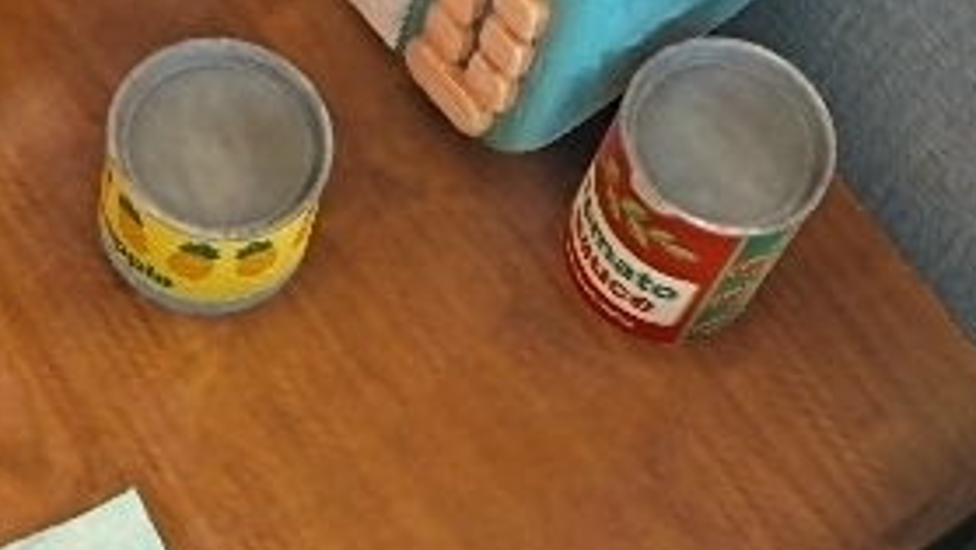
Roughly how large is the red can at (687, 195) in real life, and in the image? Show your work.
Actual span ≈ 10.2 cm
Opposite edges: (605, 319), (780, 56)
Apparent span = sqrt((780 - 605)^2 + (319 - 56)^2) = 316 px
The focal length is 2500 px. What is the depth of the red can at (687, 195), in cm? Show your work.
Distance from the camera = focal length * actual span / apparent span = 2500 * 10.2 / 316 = 80.7 cm
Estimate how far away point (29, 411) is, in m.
0.75
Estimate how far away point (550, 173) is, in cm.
81.4
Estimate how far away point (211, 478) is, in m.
0.75
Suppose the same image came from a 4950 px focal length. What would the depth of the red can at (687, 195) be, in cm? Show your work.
Distance from the camera = focal length * actual span / apparent span = 4950 * 10.2 / 316 = 159.8 cm
